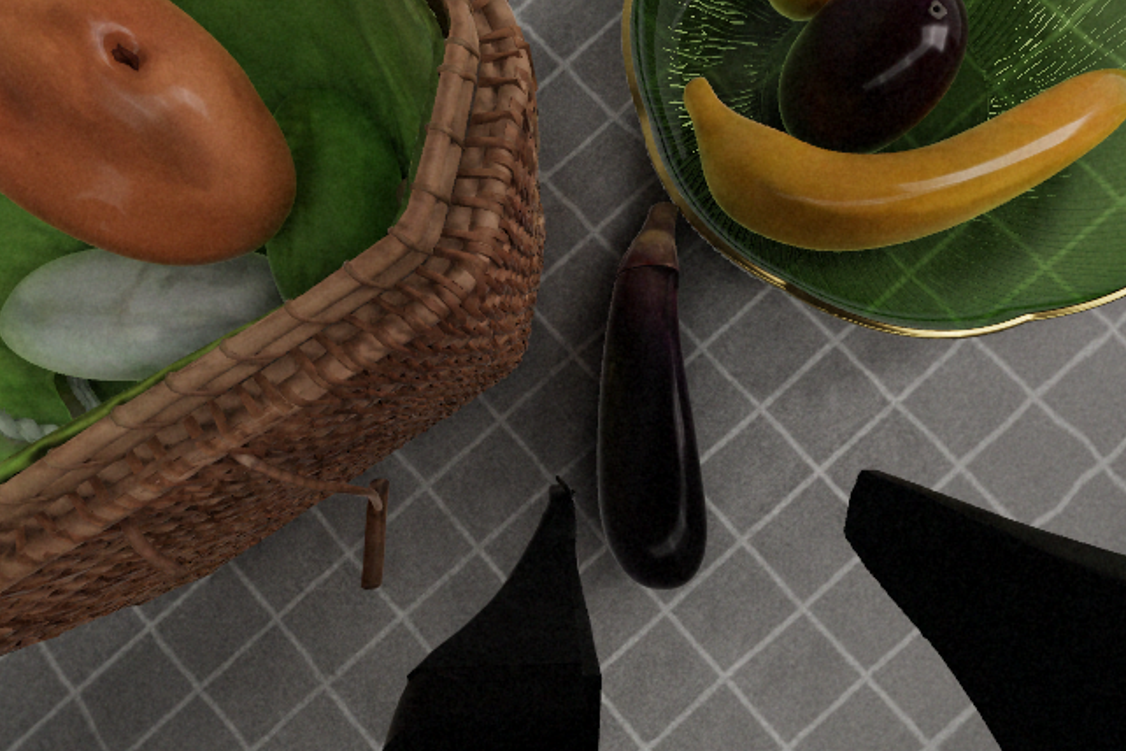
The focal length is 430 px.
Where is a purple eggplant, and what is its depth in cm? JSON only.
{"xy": [667, 472], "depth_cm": 16.0}
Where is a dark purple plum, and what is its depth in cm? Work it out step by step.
Location: (849, 62)
Edge pixels: (820, 8), (926, 115)
Size in pixels = sqrt((926 - 820)^2 + (115 - 8)^2) = 151 px
Real size: about 5.9 cm
Distance = focal length * real size / size in pixels = 430 * 5.9 / 151 = 16.8 cm
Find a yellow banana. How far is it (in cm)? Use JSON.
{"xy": [1037, 143], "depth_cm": 16.6}
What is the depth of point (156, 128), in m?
0.103
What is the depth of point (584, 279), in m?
0.213
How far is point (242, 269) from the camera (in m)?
0.169
